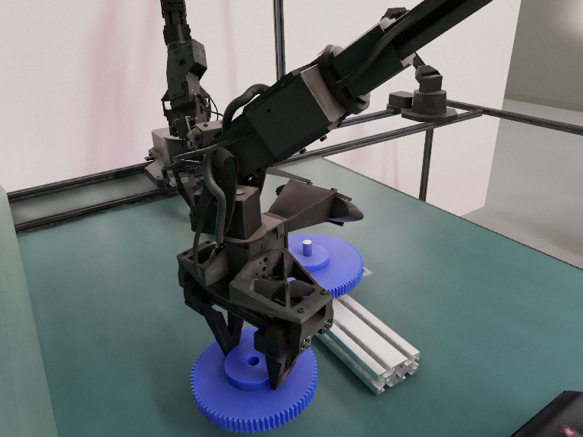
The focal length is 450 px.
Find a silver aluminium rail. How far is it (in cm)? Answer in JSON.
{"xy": [381, 359], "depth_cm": 48.0}
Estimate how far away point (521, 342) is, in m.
0.534
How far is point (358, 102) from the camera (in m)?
0.274
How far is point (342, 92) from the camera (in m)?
0.264
